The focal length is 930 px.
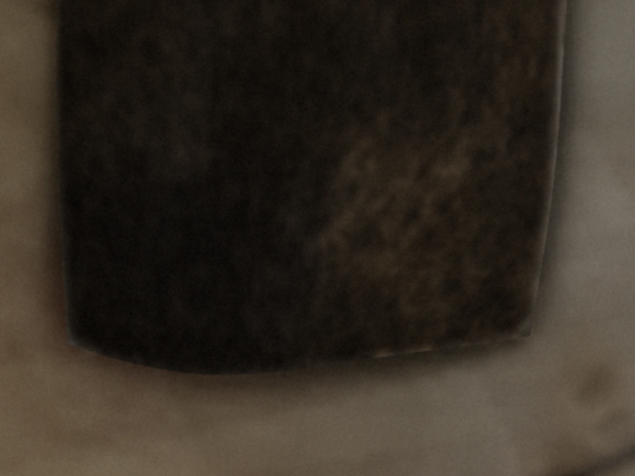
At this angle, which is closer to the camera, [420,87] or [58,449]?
[420,87]

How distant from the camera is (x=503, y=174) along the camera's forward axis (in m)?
0.18

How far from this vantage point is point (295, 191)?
178 millimetres

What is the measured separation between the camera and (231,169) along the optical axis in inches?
7.02

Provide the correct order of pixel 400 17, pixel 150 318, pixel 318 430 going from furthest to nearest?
pixel 318 430
pixel 150 318
pixel 400 17

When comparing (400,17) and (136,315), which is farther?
(136,315)

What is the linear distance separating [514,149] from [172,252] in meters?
0.07

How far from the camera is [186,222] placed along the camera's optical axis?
18.3 cm

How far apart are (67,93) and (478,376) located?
106 millimetres

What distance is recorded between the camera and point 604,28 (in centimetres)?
18.4

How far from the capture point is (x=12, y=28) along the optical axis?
185 millimetres

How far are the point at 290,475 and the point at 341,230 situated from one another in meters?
0.07

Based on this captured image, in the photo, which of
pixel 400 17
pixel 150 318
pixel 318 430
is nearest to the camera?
pixel 400 17

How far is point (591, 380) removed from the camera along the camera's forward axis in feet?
0.68

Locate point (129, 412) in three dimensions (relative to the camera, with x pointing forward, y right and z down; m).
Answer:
(0.209, -0.041, 0.039)

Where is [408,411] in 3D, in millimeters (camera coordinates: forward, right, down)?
(208, 20, 39)

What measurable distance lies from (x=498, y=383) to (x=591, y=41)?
76 mm

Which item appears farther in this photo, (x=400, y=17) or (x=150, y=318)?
(x=150, y=318)

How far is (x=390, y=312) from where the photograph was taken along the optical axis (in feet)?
0.62

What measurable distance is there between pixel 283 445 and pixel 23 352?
6.0 centimetres

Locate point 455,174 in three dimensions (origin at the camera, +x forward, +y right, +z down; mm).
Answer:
(177, 26, -12)

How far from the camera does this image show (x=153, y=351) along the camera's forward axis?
18.9 cm

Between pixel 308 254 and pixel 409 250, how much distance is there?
0.79 inches
